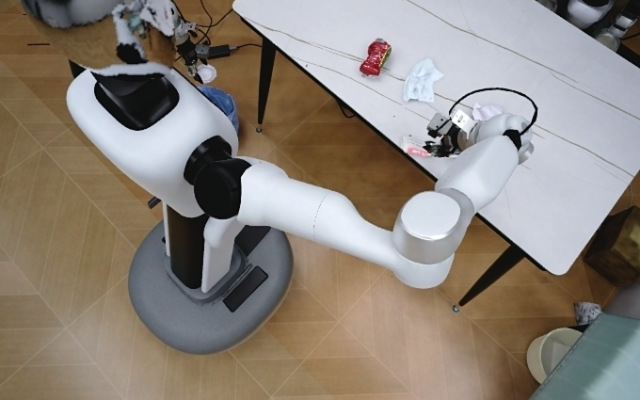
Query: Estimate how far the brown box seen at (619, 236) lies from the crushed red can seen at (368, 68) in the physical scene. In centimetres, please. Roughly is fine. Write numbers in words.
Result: one hundred thirty centimetres
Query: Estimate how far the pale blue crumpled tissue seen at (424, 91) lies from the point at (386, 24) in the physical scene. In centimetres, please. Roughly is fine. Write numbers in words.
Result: twenty-nine centimetres
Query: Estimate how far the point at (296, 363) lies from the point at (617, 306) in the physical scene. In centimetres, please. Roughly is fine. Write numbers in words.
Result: one hundred thirty-five centimetres
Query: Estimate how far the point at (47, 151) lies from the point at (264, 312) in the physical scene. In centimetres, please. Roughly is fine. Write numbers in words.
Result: one hundred thirty-seven centimetres
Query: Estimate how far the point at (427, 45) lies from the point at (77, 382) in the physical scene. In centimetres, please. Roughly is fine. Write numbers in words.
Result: one hundred eighty centimetres
